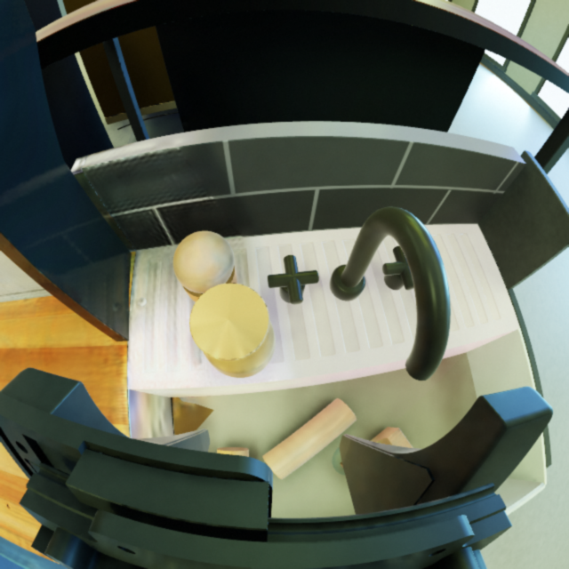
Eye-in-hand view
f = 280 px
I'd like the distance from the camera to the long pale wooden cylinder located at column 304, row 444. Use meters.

0.218 m

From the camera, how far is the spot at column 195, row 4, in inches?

5.9 in

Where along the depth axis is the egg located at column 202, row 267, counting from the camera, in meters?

0.166 m

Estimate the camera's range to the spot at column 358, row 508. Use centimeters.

10.0 cm

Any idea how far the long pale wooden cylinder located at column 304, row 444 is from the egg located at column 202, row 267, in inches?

6.7 in

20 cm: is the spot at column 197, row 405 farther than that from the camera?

yes

